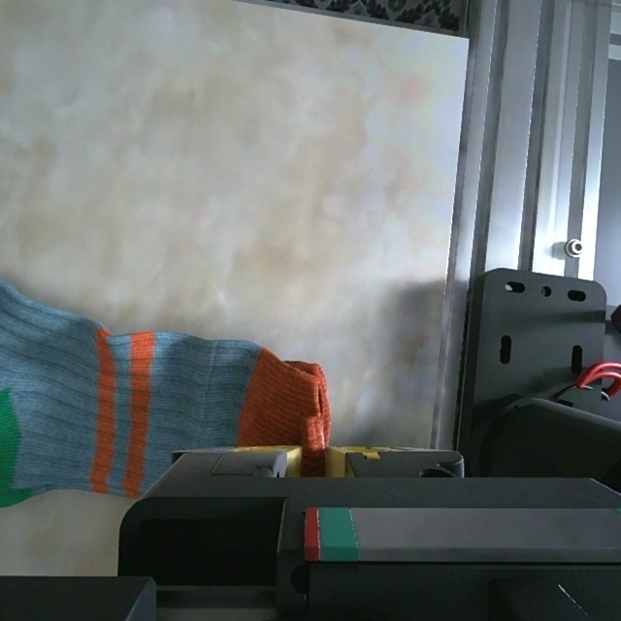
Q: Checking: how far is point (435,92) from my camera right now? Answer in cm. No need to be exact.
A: about 18 cm
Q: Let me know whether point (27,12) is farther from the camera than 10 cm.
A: yes
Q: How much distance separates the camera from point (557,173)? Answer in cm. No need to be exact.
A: about 18 cm
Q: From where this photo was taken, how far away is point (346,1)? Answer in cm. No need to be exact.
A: about 23 cm
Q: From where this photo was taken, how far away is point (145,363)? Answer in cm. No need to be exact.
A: about 14 cm
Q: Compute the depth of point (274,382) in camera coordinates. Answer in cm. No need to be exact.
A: about 12 cm
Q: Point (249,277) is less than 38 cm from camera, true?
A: yes
